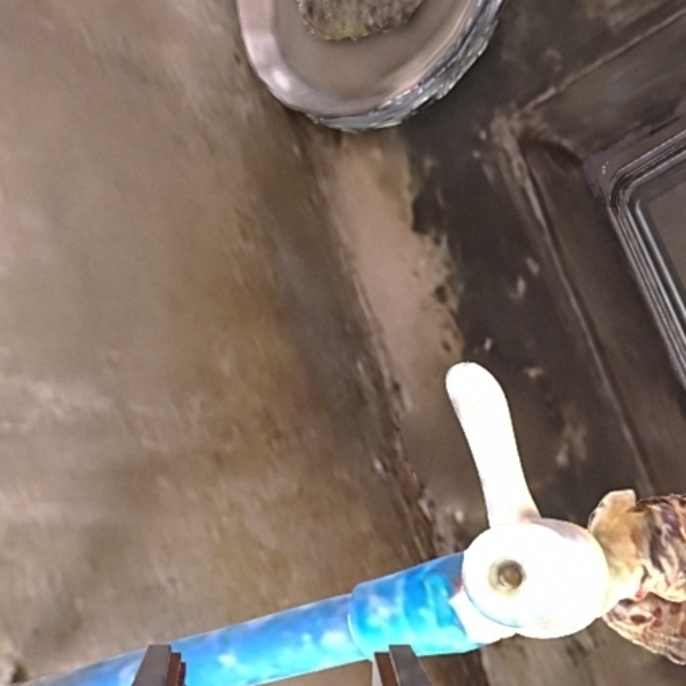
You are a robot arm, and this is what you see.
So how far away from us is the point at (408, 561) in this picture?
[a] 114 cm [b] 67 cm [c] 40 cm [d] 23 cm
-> b
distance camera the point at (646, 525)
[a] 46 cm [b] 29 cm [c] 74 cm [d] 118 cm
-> b
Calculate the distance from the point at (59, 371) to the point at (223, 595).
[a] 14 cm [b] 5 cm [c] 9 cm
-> a
